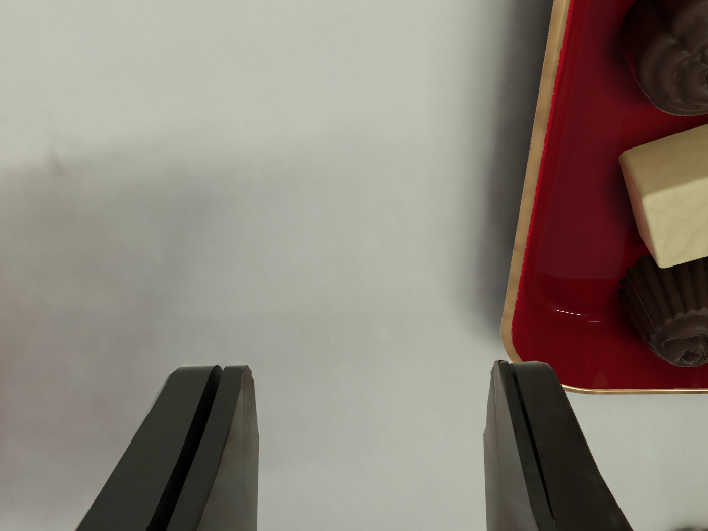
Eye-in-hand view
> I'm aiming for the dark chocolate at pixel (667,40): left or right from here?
Easy: right.
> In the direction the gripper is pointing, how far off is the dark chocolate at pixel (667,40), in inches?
Estimated 3.4 in.
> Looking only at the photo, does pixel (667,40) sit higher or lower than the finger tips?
In the photo, pixel (667,40) appears higher than the finger tips.
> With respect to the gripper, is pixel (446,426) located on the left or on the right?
Confirmed: right.
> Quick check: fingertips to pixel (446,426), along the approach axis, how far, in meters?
Still 0.151 m.
